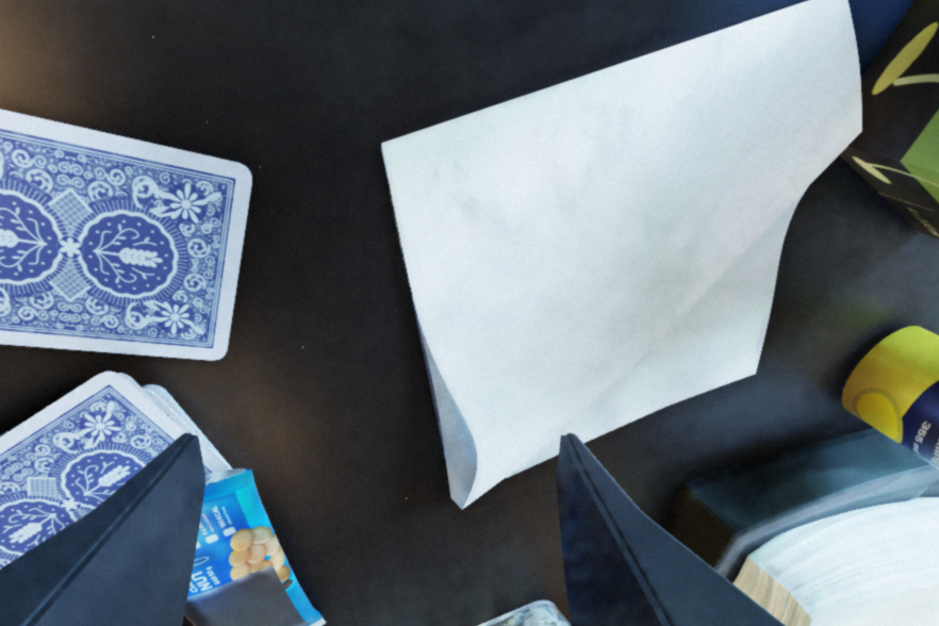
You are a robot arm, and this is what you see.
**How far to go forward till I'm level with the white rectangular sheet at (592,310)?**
approximately 11.3 centimeters

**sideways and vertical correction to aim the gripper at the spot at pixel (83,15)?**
7.0 centimeters to the left, then 8.6 centimeters up

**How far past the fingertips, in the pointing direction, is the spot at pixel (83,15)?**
approximately 5.4 centimeters

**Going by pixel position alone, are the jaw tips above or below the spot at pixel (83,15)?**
below

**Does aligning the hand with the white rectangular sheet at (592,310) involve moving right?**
yes

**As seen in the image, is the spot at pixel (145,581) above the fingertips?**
no

